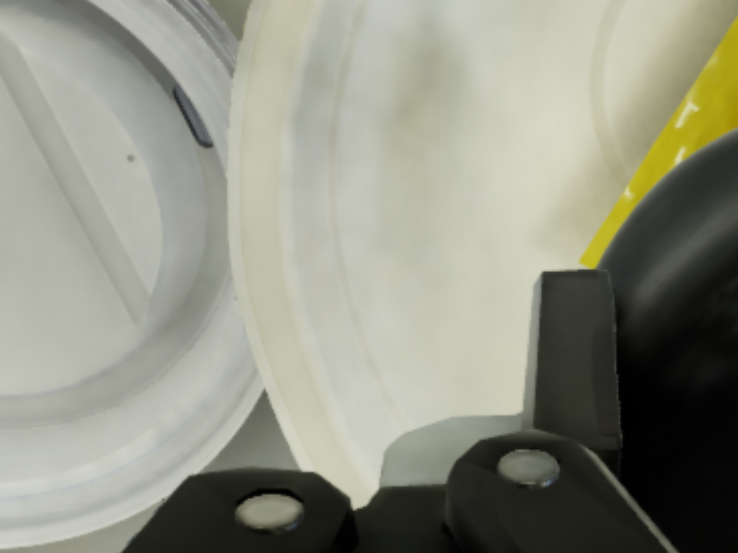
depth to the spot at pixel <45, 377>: 9.9 inches
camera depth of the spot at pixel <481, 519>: 4.5 inches
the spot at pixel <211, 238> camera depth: 9.6 inches
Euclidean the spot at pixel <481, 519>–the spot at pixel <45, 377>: 5.8 inches
